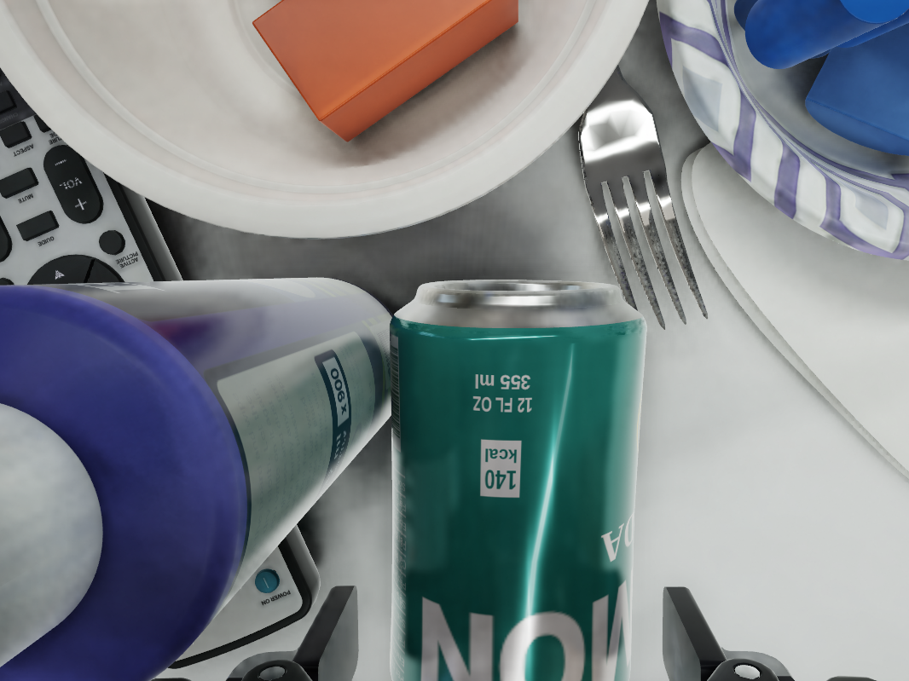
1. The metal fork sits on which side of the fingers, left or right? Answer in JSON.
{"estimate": "right"}
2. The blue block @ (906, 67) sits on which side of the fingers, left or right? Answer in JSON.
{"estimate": "right"}
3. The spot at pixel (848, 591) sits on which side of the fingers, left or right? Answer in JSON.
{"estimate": "right"}
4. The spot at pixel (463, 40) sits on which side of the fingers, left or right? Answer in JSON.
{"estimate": "left"}
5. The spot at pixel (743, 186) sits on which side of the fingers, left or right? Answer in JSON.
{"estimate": "right"}
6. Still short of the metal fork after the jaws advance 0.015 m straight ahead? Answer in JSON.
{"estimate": true}
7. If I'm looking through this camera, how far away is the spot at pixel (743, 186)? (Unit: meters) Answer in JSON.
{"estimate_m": 0.206}
